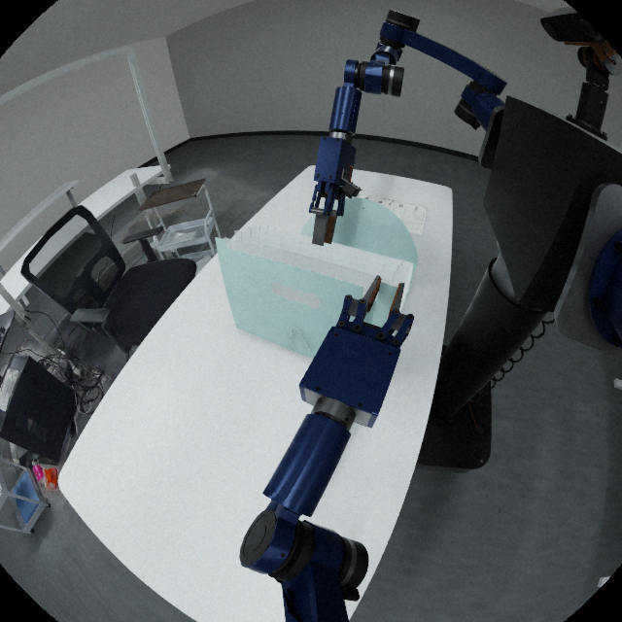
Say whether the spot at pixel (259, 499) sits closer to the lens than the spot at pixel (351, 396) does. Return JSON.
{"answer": false}
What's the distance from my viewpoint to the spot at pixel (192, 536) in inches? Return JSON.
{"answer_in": 13.9}
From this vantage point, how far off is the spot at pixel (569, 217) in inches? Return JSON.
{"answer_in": 7.6}
